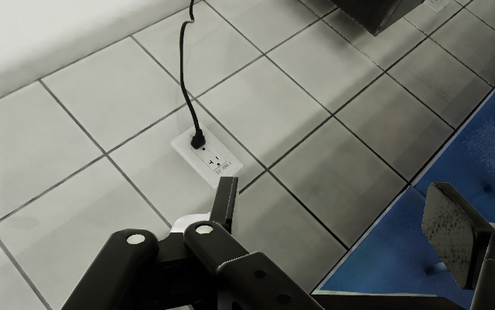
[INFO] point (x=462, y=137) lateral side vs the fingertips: right
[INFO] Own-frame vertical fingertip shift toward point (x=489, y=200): down
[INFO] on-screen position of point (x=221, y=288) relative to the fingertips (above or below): below
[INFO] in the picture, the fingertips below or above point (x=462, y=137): below
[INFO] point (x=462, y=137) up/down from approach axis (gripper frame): down by 5 cm
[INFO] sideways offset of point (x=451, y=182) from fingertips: right by 14 cm
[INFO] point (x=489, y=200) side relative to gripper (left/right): right
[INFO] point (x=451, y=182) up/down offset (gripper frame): down by 7 cm
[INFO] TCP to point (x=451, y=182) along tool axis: 17 cm
